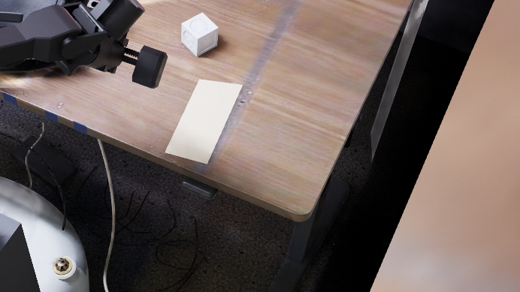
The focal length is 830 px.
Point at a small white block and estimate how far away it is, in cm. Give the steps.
Location: (202, 40)
Opposite edges: (186, 21), (213, 48)
Span in pixels = sqrt((213 - 186)^2 + (48 - 21)^2) = 38 px
True span ≈ 7.9 cm
Depth = focal length * true span / span in pixels = 830 * 7.9 / 38 = 172.6 cm
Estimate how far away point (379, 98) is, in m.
2.733
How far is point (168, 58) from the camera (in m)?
1.661
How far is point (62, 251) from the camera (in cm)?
196.4
